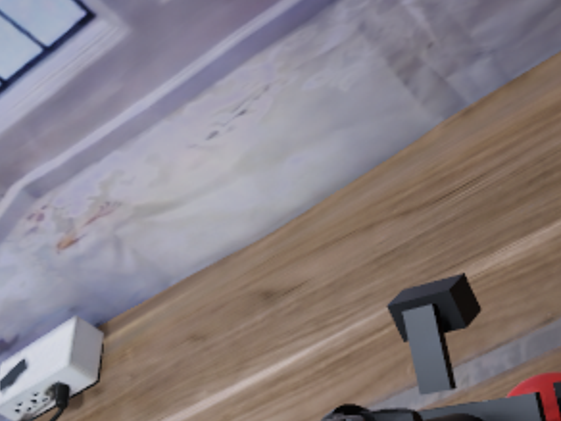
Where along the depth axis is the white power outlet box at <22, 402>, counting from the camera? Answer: About 114.2 centimetres
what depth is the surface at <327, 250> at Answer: About 97.5 centimetres
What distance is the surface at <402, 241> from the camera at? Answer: About 91.2 centimetres
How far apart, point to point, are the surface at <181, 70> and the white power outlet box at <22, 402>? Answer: About 47.3 centimetres
